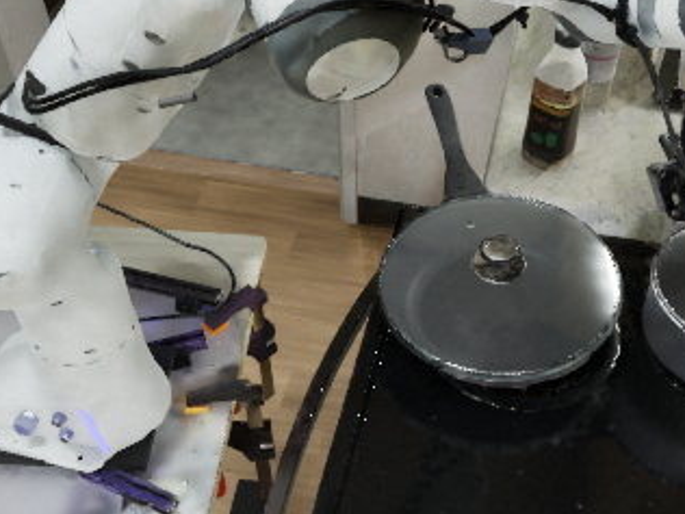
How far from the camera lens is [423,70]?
2.088 metres

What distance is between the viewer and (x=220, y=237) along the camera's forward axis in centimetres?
128.3

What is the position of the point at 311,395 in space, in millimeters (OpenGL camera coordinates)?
(-37, -164, -1048)

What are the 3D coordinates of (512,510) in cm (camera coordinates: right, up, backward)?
(17.0, -25.3, -87.4)

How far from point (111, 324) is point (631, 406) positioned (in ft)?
1.820

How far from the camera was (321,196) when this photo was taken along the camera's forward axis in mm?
2576

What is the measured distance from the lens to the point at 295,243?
2443 millimetres

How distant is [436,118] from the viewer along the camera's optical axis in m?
1.152

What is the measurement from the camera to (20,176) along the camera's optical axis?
0.740 m

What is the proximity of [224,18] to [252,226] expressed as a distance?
6.126ft

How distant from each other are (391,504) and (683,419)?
33.0 centimetres

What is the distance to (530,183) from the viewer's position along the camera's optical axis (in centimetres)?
128.8

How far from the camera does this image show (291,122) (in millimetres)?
2802

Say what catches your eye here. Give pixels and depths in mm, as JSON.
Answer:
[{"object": "brown bottle", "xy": [549, 83], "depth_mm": 1210}, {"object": "pan", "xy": [460, 185], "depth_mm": 1104}, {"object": "glass lid", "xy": [471, 298], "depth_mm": 950}]
